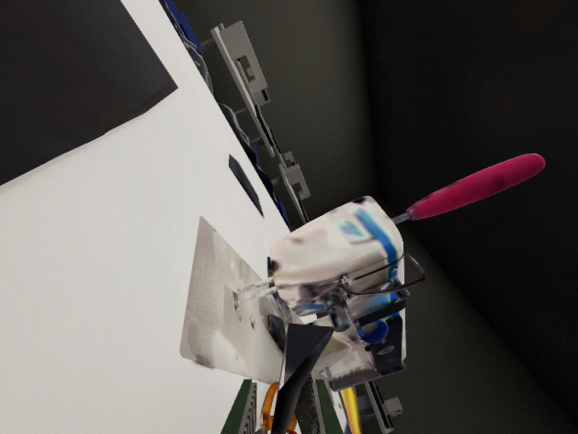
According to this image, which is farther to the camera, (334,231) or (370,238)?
(334,231)

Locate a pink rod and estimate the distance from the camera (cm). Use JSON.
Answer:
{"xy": [496, 176], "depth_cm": 26.7}

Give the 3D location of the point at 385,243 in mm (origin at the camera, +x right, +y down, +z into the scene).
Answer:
(110, 32, 247)

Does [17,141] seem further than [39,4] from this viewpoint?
No

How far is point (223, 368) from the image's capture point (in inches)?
8.72

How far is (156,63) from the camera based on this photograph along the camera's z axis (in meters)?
0.35

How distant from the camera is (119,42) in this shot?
272mm

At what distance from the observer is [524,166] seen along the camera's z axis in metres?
0.27

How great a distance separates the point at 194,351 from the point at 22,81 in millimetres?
228

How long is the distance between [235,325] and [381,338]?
0.809 ft

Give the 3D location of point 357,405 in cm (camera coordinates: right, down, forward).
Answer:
(25.3, 70.1, 79.4)

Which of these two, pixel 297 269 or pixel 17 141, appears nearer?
pixel 17 141

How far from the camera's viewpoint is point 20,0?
0.16m

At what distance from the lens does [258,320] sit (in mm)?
346

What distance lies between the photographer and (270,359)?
0.33 meters

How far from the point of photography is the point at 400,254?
0.851 ft

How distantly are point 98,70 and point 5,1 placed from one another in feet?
0.20

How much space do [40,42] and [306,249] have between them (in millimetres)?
295

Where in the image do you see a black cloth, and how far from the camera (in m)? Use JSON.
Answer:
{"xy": [233, 162], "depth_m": 0.598}
